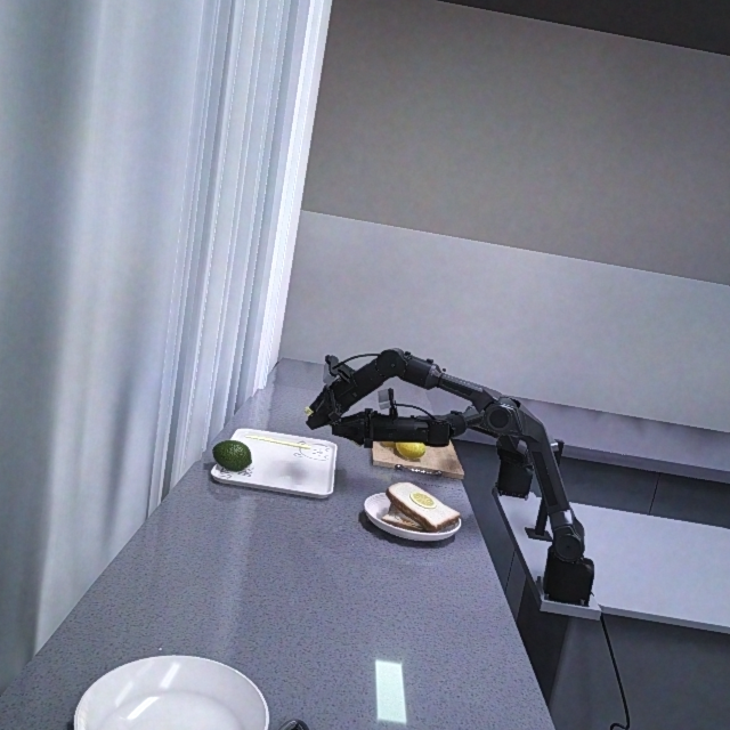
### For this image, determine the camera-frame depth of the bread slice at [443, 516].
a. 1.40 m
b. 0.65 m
a

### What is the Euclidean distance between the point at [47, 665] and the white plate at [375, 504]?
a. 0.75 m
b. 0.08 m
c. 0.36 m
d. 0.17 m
a

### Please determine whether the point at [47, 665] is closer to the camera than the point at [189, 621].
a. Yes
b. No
a

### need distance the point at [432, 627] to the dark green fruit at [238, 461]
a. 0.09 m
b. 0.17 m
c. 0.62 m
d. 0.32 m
c

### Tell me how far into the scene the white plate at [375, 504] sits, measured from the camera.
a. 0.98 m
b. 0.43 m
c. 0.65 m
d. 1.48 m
d

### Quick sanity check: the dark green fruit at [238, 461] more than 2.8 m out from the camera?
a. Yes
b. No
b

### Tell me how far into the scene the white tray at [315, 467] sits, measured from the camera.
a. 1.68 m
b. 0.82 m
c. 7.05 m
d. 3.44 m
a

